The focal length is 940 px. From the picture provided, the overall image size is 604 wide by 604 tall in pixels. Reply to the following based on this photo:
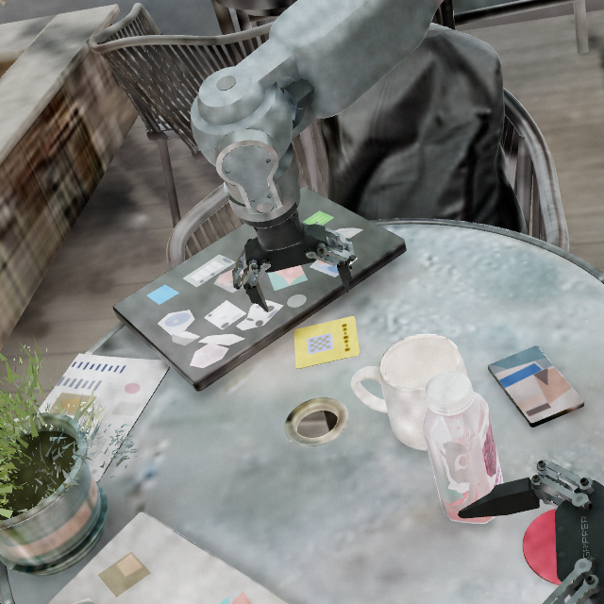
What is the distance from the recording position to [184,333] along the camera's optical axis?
4.056 ft

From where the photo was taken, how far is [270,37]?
2.879 ft

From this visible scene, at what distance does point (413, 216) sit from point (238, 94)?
2.152 ft

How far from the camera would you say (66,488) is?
37.24 inches

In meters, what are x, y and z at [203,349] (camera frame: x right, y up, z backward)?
(-0.126, -0.061, -1.201)

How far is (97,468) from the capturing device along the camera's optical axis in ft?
3.666

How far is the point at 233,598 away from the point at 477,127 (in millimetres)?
825

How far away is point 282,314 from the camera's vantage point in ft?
3.986

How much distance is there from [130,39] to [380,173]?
849 millimetres

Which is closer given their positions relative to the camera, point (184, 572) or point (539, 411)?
point (184, 572)

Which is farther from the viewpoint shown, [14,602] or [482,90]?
[482,90]

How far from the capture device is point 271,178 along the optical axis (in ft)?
2.861

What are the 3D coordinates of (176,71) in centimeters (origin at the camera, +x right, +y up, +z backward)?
(-28.6, 52.8, -214.5)

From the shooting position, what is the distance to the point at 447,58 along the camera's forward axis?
1428mm

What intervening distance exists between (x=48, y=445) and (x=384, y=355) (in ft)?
1.252

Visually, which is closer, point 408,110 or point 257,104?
point 257,104

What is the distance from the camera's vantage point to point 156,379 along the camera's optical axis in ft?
3.999
